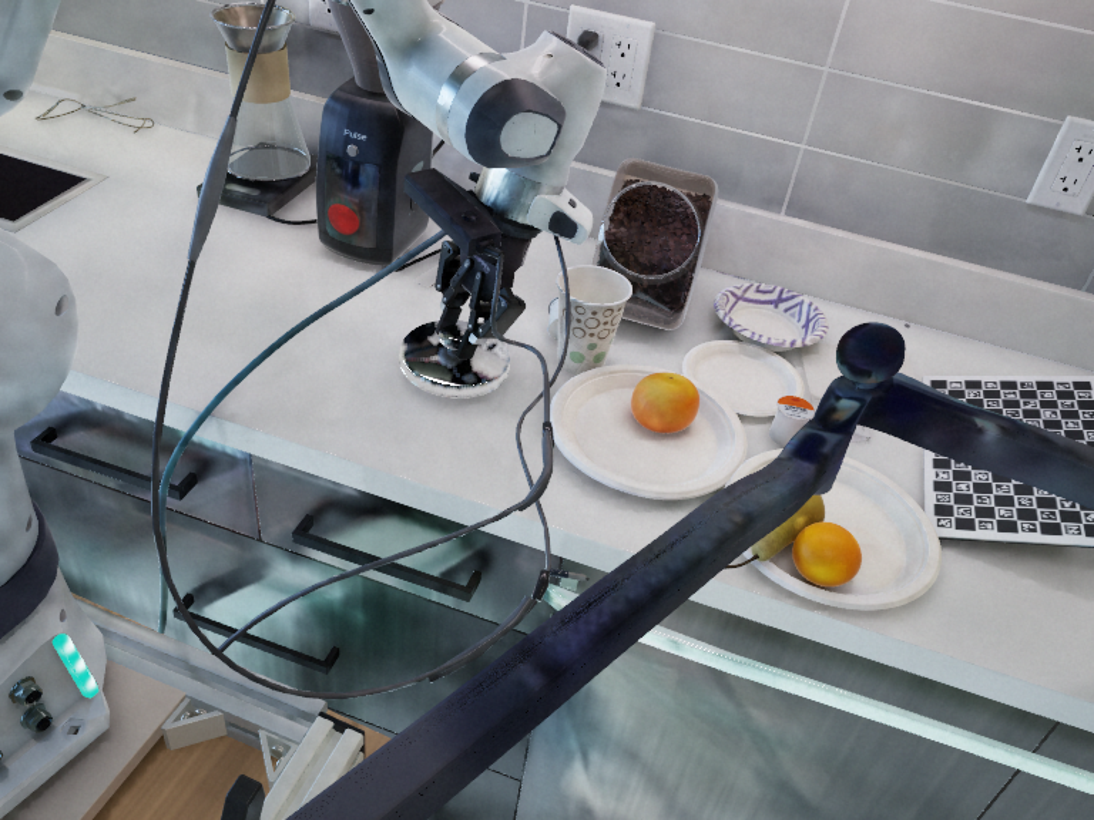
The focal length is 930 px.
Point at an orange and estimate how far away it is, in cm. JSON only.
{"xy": [658, 396], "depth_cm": 103.3}
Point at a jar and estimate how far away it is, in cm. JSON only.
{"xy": [641, 207], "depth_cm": 118.8}
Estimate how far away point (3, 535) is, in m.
0.545
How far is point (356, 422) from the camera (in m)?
1.020
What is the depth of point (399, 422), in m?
1.028
